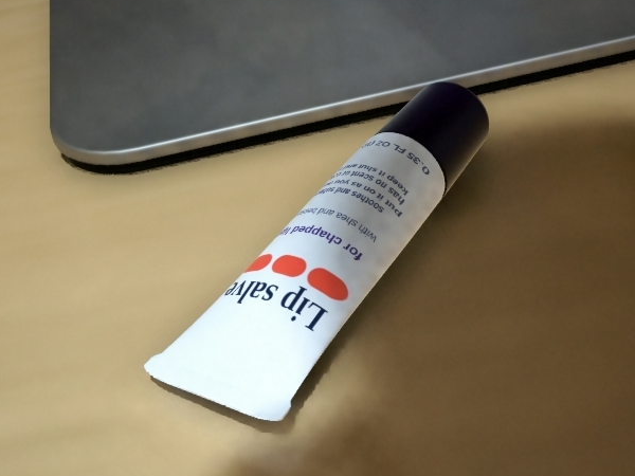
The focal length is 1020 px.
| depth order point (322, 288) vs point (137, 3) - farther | Point (137, 3). |
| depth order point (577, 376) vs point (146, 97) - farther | Point (146, 97). |
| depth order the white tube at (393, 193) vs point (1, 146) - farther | Point (1, 146). |
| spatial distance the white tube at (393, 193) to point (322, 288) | 0.9 in. |
